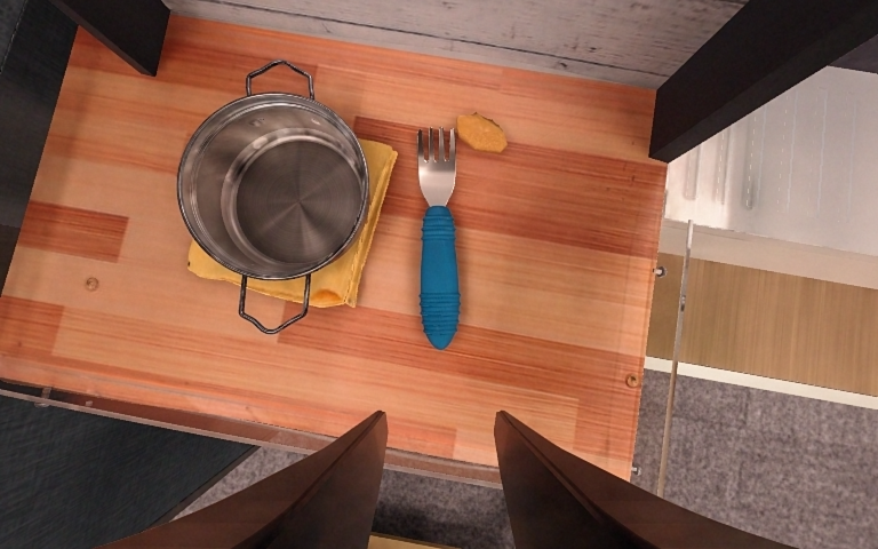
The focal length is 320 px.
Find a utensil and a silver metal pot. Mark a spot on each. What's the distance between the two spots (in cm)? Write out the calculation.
Utensil: at (433, 269), depth ≈ 18.5 cm
Silver metal pot: at (274, 204), depth ≈ 19.7 cm
Difference in the image plane ≈ 10.4 cm
Depth difference = 19.7 - 18.5 = 1.2 cm
Distance = sqrt(difference in the image plane^2 + depth difference^2) = sqrt(10.4^2 + 1.2^2) = 10.5 cm
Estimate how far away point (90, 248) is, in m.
0.204
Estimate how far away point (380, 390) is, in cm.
19.7
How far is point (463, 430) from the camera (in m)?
0.194
